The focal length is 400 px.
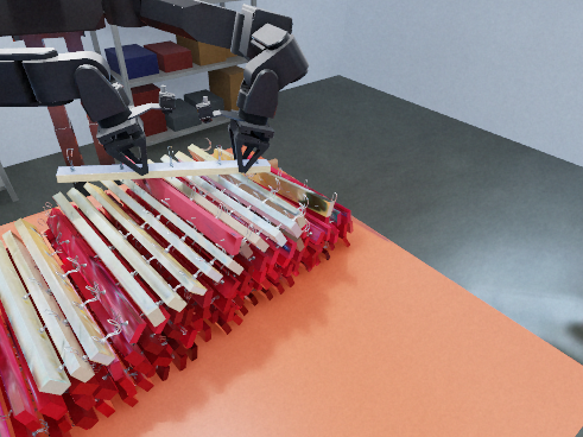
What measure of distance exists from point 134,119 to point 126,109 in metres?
0.023

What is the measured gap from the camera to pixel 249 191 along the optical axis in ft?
2.762

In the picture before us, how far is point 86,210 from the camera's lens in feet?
2.447

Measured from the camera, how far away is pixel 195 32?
3.107ft

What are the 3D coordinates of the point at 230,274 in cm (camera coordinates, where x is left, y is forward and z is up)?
(10.5, 68.3, -9.7)

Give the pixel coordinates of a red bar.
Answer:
[20, 399]

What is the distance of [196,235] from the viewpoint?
2.251 feet

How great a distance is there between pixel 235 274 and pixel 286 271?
201mm

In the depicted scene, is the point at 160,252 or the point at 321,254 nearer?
the point at 160,252

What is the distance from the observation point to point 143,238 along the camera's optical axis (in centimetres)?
68.9

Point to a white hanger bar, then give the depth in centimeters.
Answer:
(170,169), 73.6 centimeters

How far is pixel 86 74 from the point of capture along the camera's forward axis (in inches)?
23.23

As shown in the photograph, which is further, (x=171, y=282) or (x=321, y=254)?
(x=321, y=254)

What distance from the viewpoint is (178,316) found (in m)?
0.629

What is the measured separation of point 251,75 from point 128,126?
0.222 meters

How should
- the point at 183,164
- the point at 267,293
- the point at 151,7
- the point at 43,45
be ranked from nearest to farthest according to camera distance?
the point at 183,164 < the point at 267,293 < the point at 151,7 < the point at 43,45

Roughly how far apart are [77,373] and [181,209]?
30.5cm

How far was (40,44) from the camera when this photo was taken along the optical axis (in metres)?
1.046

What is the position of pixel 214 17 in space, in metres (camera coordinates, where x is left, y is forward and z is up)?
(0.182, 0.937, 0.473)
